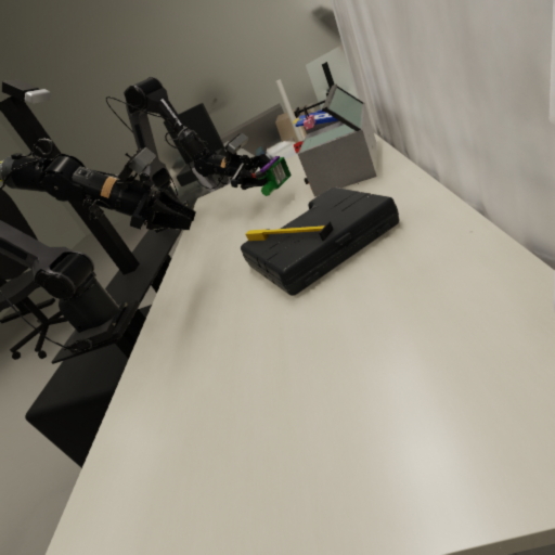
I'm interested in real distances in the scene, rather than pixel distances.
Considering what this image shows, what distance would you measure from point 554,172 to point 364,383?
0.325 m

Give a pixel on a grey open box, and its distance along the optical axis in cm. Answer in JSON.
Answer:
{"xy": [338, 139], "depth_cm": 96.6}

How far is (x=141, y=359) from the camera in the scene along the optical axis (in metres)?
0.751

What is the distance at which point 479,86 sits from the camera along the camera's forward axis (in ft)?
1.711

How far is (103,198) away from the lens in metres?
0.689

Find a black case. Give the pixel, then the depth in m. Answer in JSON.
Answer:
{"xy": [304, 265], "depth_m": 0.690}

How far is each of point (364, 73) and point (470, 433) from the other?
1.064 m

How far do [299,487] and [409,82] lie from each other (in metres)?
0.761

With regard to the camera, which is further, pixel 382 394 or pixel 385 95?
pixel 385 95

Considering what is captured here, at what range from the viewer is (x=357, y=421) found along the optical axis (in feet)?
1.464

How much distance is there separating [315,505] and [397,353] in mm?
206

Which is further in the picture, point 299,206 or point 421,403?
point 299,206

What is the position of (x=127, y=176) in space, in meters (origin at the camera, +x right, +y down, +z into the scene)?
(-0.259, -0.175, 0.678)

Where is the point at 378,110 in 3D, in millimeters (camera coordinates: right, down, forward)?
(297, -490, 1151)

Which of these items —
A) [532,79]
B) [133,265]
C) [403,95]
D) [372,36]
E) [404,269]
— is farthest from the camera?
[133,265]

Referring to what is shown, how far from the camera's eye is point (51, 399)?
121.6cm

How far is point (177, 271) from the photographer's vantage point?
3.410 ft

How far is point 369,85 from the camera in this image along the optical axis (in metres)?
1.144

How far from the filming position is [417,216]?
760 mm
